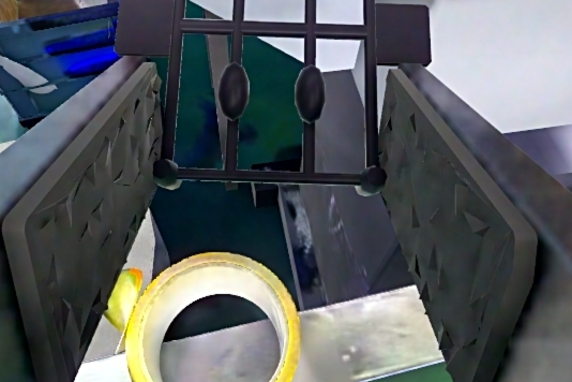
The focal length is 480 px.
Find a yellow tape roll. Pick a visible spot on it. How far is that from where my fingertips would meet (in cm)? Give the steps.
Where the fingertips would meet: pixel (270, 121), depth ≈ 9.1 cm
Yellow tape roll: pixel (256, 283), depth ≈ 27.8 cm
Forward = object depth - fingertip depth = 27.8 - 9.1 = 18.7 cm
Right of the fingertips ≈ -0.8 cm
Down from the fingertips ≈ 7.9 cm
Distance = sqrt(forward^2 + right^2 + down^2) = sqrt(18.7^2 + (-0.8)^2 + 7.9^2) = 20.3 cm
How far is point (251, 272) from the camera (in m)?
0.27
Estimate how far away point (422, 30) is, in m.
0.10
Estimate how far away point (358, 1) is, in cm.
36.3
